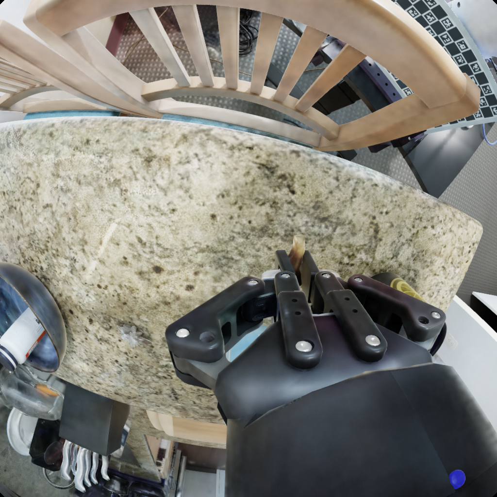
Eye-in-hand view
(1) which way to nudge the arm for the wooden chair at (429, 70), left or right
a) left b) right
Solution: b
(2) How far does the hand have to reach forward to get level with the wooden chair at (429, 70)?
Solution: 1.6 centimetres
